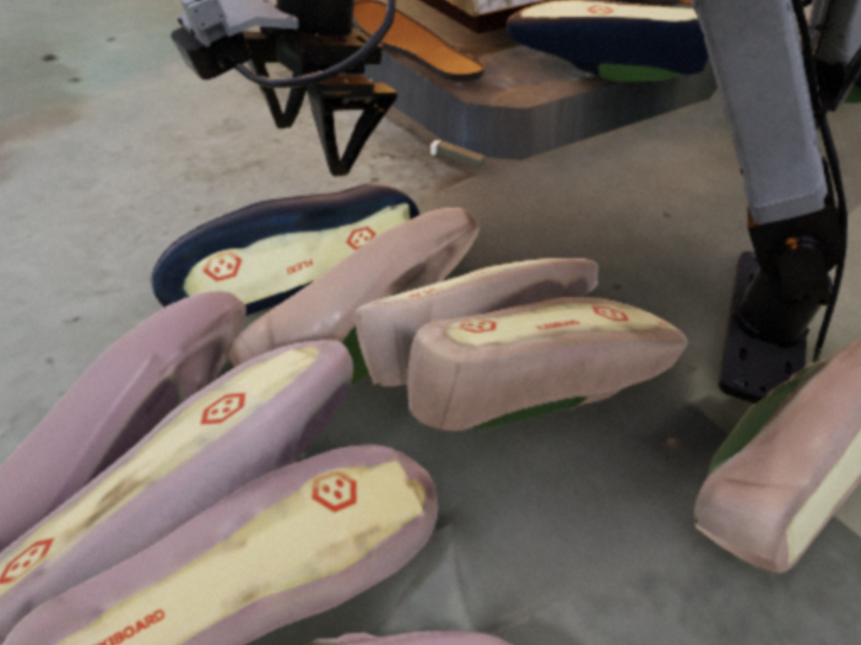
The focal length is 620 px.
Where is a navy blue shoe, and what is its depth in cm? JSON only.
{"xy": [603, 48], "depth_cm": 73.7}
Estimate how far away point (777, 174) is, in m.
0.458
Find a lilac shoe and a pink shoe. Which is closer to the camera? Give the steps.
Lilac shoe: at (260, 541), depth ≈ 34.7 cm
Pink shoe: at (519, 346), depth ≈ 43.0 cm
Compare the depths: 34.7 < 43.0
Closer: lilac shoe
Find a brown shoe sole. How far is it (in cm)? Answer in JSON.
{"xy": [407, 44], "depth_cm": 80.2}
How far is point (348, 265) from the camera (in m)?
0.495
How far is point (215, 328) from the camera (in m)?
0.462
